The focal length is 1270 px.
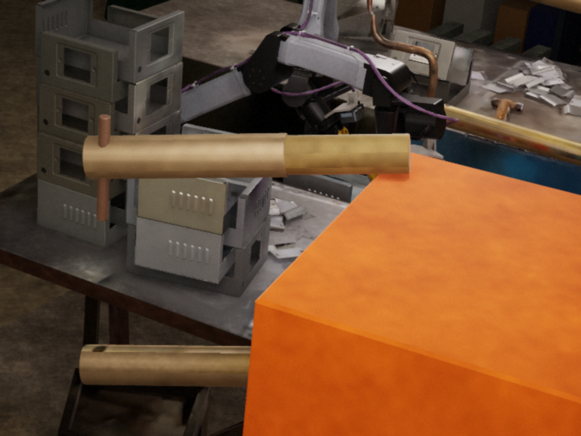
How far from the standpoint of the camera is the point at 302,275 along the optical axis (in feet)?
4.568

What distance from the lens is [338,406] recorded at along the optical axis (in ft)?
4.406

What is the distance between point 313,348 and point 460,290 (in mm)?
184

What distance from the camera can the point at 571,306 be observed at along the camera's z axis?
1.382 metres

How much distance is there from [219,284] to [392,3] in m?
1.549

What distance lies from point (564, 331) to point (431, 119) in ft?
3.222

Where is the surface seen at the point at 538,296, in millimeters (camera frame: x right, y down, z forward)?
(272, 86, 1396)

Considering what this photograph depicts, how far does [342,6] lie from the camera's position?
349.2cm

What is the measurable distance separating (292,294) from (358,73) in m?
1.009

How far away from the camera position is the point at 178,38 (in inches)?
88.59

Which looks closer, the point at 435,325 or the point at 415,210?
the point at 435,325

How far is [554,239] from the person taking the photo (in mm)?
1526

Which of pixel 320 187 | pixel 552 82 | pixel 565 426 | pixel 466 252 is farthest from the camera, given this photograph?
pixel 552 82

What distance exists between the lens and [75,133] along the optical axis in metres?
2.229

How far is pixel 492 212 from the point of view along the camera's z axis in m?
1.580

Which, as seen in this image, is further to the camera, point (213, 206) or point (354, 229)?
point (213, 206)

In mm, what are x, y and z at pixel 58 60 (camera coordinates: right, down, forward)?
(-400, -271, 2189)

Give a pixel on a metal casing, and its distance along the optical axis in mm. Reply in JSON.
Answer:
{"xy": [181, 247], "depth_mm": 2129}
